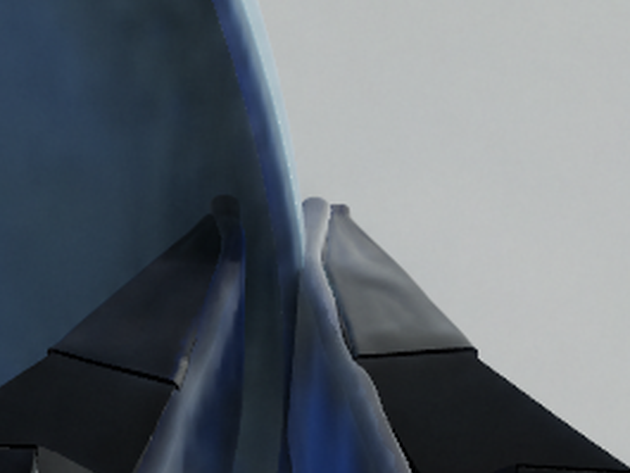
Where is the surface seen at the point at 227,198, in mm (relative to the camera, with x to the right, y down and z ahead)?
(-8, -4, 132)

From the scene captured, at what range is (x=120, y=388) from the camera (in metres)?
0.094

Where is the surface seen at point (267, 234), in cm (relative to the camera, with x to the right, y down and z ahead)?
(-0.5, 0.0, 13.5)

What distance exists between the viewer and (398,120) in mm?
671

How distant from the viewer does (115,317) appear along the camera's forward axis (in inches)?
4.13

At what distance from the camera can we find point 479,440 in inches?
3.47

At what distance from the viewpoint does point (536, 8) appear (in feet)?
2.263

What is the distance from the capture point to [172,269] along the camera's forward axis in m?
0.116

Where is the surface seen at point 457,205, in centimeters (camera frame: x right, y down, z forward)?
(6.7, -1.5, 66.0)

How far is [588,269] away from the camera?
0.654m

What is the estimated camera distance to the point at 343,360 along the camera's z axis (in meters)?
0.099

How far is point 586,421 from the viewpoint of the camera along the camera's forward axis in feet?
2.083
